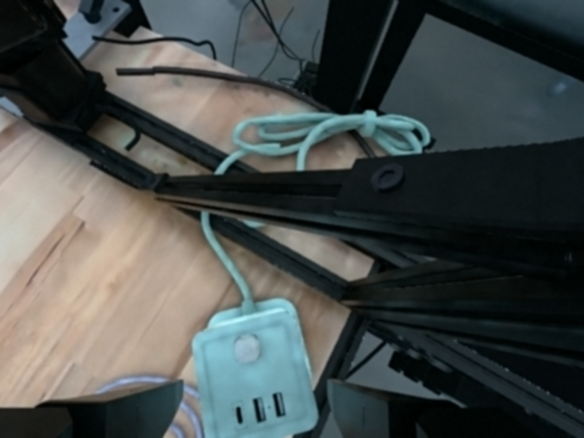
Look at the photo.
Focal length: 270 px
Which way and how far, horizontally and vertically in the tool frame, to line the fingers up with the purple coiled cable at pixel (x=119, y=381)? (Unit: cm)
It's 12.2 cm left and 3.4 cm down in the gripper's frame.
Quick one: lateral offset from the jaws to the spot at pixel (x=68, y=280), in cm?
My estimate is 18.7 cm left.
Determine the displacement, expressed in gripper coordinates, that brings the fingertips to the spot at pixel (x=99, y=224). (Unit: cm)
Using the gripper's own axes, the move from the fingertips to the spot at pixel (x=99, y=224) is 16.6 cm left, 10.5 cm up and 10.9 cm forward.
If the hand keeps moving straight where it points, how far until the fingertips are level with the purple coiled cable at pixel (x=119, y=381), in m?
Still 0.075 m.
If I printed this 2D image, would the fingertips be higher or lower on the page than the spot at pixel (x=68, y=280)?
In the 2D image, the fingertips appear lower than the spot at pixel (x=68, y=280).
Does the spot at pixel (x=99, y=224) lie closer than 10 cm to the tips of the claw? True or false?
false
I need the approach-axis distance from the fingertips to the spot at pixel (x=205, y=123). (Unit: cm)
Around 13.3 cm forward.
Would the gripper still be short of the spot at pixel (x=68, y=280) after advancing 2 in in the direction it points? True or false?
true
